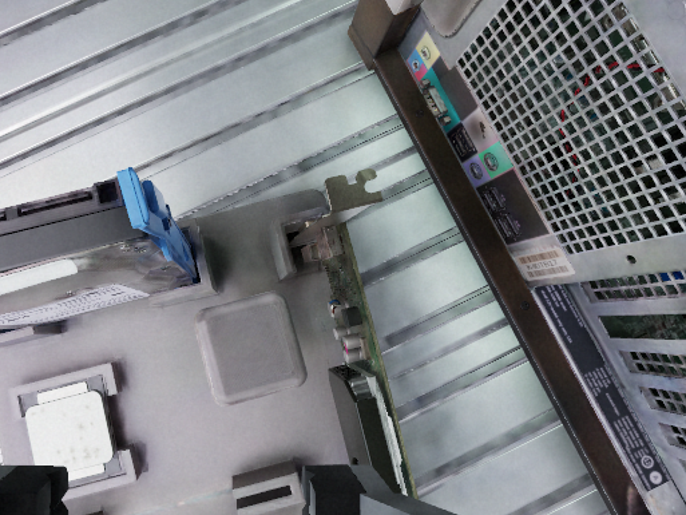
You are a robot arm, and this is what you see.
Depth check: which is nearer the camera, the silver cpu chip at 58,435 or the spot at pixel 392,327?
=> The silver cpu chip at 58,435.
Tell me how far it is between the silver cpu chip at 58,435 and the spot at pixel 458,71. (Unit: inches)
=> 11.2 in.
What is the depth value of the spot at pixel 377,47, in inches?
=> 11.6 in.
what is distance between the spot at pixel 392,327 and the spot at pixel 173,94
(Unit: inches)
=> 8.1 in.
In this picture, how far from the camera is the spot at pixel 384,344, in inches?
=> 12.3 in.
